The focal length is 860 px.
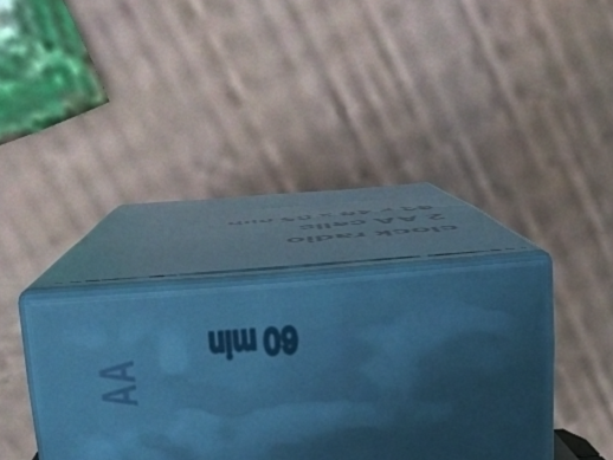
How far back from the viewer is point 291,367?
0.362 ft

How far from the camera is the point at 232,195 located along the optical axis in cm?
24.3

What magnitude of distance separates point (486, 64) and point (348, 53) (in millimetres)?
38

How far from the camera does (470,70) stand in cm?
24.0

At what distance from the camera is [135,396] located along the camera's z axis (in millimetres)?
110

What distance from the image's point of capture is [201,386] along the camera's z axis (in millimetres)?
110

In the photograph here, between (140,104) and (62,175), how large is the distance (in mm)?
30

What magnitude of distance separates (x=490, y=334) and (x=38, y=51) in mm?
165

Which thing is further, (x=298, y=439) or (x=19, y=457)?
(x=19, y=457)

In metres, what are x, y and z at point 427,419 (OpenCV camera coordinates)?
(0.016, 0.025, 0.113)

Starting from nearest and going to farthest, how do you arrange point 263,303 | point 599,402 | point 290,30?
point 263,303, point 290,30, point 599,402

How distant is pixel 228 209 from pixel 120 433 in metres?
0.064

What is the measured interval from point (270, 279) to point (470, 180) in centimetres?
14.6

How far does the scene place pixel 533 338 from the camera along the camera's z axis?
0.366 ft

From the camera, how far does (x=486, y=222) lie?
132mm

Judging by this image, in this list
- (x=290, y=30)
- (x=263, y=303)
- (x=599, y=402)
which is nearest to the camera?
(x=263, y=303)

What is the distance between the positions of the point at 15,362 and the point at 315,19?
13.0 cm

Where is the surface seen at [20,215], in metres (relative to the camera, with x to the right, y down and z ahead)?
(-0.081, -0.004, 0.242)

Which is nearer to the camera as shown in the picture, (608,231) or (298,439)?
(298,439)

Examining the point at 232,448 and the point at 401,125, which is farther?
the point at 401,125

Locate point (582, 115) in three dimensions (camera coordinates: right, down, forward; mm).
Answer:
(77, -32, 243)

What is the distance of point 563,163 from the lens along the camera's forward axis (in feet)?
0.803

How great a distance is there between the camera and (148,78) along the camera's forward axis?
237mm
